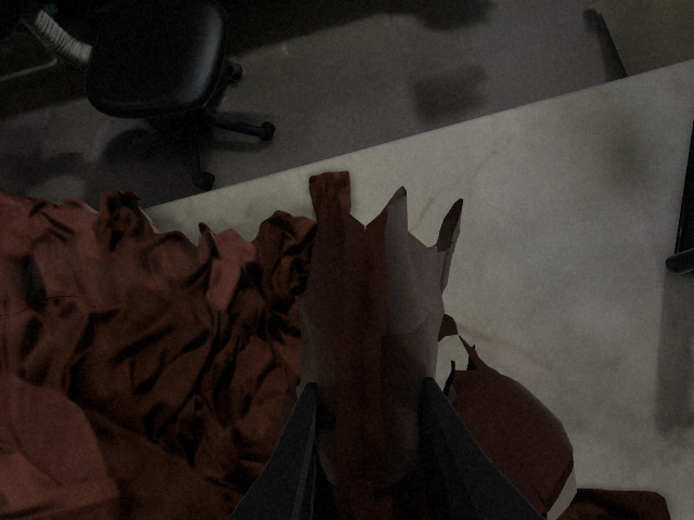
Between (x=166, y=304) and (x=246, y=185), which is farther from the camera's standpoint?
(x=246, y=185)

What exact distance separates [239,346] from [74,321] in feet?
0.407

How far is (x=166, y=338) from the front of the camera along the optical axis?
0.314 meters

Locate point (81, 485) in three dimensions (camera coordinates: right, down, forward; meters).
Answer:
(-0.154, 0.132, 0.244)

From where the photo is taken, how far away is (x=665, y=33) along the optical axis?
53.76 inches

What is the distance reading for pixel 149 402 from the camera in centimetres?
28.5

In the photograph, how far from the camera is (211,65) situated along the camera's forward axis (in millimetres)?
1167

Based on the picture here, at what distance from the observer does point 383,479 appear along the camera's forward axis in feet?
0.362

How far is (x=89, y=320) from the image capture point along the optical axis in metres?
0.315

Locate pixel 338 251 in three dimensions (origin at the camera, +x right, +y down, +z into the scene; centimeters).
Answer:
(-0.2, -0.2, 10.8)

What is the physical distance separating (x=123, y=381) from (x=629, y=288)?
0.501 meters

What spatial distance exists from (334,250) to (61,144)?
1.799 metres

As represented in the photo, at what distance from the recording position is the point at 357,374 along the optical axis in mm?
113

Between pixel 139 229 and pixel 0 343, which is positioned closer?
pixel 0 343

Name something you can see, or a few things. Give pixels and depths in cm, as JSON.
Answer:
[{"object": "black chair", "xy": [162, 79], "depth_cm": 115.2}]

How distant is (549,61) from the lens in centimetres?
159.5

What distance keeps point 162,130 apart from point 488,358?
1.365 meters
